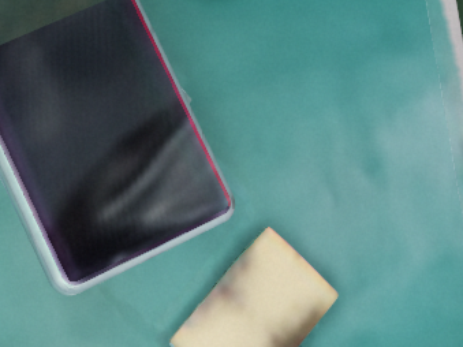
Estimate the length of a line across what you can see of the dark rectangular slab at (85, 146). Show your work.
Actual size ≈ 7.6 cm
Endpoints: (4, 185), (186, 99)
Apparent size = √((186 − 4)² + (185 − 99)²) = 201 px
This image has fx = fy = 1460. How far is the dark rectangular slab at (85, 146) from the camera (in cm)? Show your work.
Distance from the camera = focal length × actual size / apparent size = 1460 × 7.6 / 201 = 55.2 cm
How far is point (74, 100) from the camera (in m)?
0.526
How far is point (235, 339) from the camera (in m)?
0.600
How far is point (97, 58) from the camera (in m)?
0.533
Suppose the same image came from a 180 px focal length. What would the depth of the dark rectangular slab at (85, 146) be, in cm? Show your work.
Distance from the camera = focal length × actual size / apparent size = 180 × 7.6 / 201 = 6.8 cm
